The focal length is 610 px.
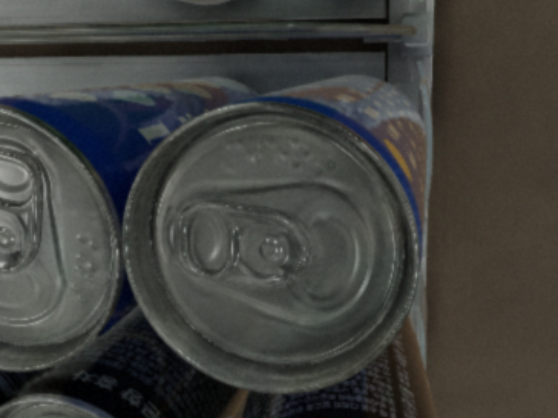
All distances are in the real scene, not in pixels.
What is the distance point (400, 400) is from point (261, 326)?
0.150ft

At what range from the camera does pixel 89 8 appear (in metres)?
0.24

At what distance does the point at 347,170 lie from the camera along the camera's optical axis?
102mm

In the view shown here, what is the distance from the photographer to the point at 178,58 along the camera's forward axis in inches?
9.43

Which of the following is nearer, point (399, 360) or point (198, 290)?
point (198, 290)

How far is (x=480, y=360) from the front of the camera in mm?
251

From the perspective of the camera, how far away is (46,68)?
25.4cm

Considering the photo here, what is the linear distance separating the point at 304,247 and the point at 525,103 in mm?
153

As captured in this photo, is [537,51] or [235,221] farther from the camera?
[537,51]

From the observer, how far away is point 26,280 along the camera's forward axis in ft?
0.40

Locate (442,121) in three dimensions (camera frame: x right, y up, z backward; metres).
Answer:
(0.062, 0.033, -0.232)

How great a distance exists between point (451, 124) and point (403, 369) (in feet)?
0.36

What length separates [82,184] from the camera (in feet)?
0.38

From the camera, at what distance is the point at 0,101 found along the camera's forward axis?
0.12m

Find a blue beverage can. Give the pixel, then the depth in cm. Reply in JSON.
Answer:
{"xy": [275, 287], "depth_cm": 10.9}

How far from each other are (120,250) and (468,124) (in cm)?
16.0

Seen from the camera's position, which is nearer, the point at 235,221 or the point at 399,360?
the point at 235,221

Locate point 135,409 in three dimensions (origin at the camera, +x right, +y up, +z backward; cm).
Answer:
(-3.4, -4.7, -14.7)
